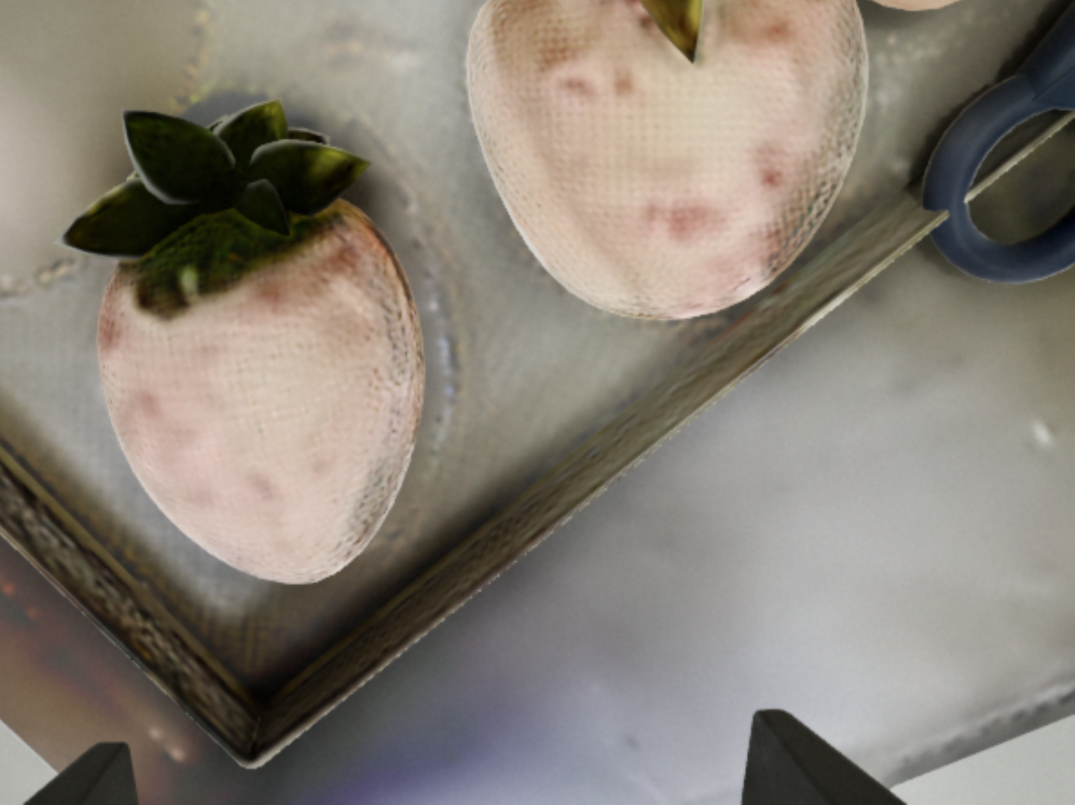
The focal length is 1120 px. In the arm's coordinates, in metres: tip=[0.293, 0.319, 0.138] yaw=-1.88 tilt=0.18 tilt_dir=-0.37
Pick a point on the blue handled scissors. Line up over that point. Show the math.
Blue handled scissors: at (1032, 84)
Spot straight below the gripper: (435, 435)
Offset right in the image ≈ 0.101 m
Offset up in the image ≈ 0.066 m
Image right, in the arm's axes = (cos(yaw), sin(yaw)) = (cos(-1.88), sin(-1.88)) = (-0.304, -0.953)
Image up, in the arm's axes = (-sin(yaw), cos(yaw)) = (0.953, -0.304)
Move = offset right * image right + offset up * image up = 0.101 * (-0.304, -0.953) + 0.066 * (0.953, -0.304) = (0.032, -0.116) m
Goal = tip + move = (0.293, 0.319) + (0.032, -0.116) = (0.325, 0.203) m
Length of the move = sqrt(0.032^2 + (-0.116)^2) = 0.120 m
Lined up already (within 0.02 m)? 0.120 >= 0.02, so no
